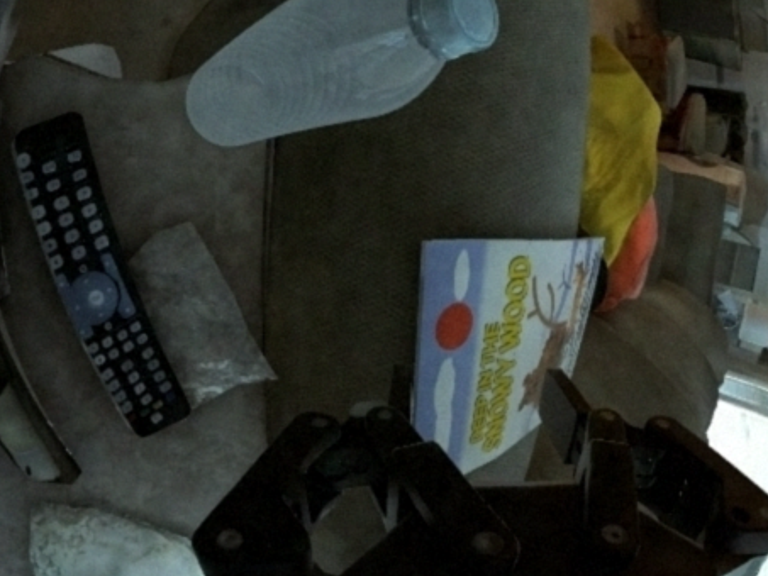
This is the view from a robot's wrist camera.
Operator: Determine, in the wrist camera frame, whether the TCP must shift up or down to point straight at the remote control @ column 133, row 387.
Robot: Down.
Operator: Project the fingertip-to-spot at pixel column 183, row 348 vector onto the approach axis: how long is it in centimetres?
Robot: 7 cm.
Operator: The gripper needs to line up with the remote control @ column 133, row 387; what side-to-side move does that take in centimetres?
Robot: 19 cm left.
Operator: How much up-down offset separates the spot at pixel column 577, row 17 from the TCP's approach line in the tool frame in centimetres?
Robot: 22 cm up.
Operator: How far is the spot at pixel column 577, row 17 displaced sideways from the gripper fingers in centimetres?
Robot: 10 cm right.
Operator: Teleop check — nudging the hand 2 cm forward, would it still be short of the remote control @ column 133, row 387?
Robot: Yes.
